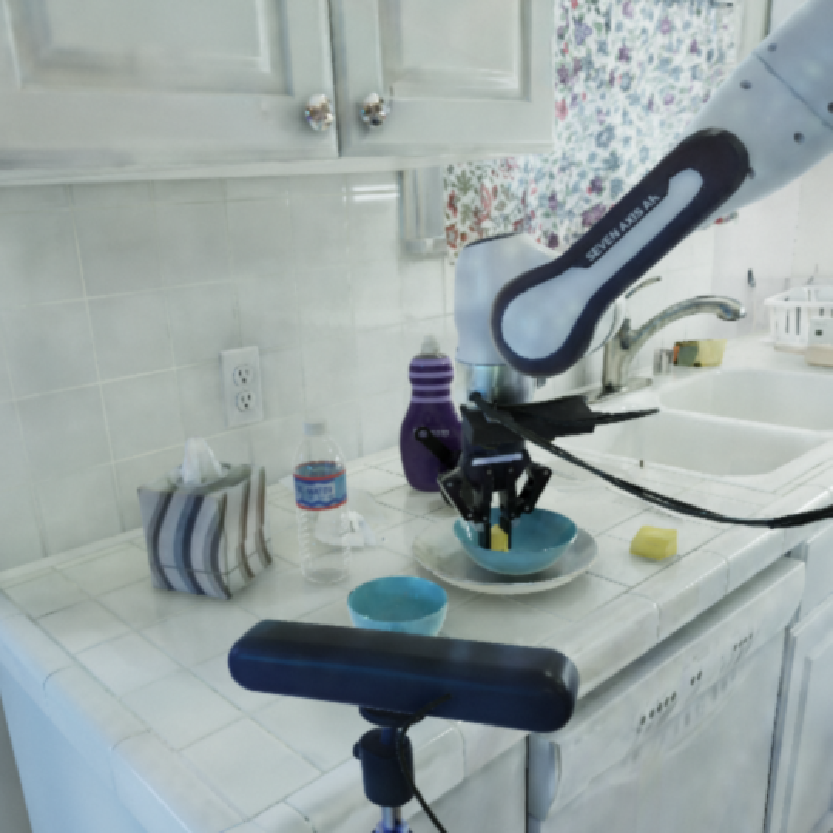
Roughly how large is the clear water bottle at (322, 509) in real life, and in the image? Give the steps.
Physical size ≈ 17.7 cm
Edges: (316, 435), (328, 581)
Size in pixels = √((328 - 316)² + (581 - 435)²) = 146 px
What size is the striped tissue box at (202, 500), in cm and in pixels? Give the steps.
Physical size ≈ 19.2 cm
Edges: (196, 435), (212, 596)
Size in pixels = √((212 - 196)² + (596 - 435)²) = 162 px
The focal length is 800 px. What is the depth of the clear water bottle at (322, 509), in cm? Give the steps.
Distance from the camera = focal length × physical size / size in pixels = 800 × 17.7 / 146 = 97.0 cm
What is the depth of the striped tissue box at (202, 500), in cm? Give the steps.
Distance from the camera = focal length × physical size / size in pixels = 800 × 19.2 / 162 = 94.8 cm
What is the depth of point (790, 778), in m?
1.341
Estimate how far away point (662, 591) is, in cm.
89.2
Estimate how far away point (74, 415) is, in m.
1.059
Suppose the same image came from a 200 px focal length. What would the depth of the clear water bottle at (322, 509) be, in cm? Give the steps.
Distance from the camera = focal length × physical size / size in pixels = 200 × 17.7 / 146 = 24.2 cm
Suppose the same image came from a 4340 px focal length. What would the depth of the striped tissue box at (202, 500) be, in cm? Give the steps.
Distance from the camera = focal length × physical size / size in pixels = 4340 × 19.2 / 162 = 514.4 cm
